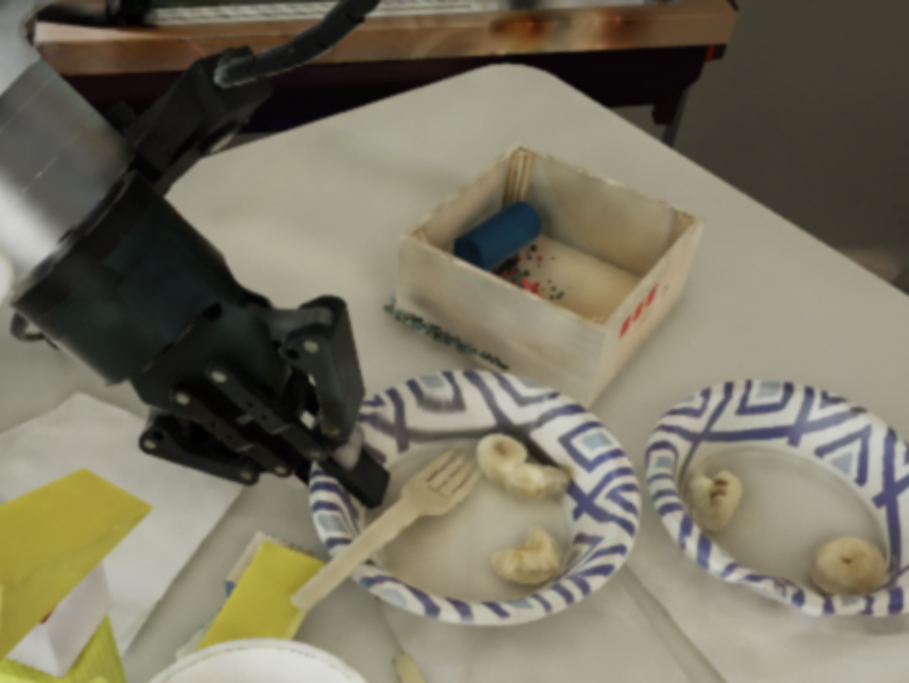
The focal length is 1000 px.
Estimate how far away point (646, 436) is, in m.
0.557
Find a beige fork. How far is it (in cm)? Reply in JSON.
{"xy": [328, 578], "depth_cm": 40.7}
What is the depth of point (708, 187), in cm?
73.2
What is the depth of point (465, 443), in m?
0.516
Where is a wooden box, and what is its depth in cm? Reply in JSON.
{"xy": [634, 248], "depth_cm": 63.2}
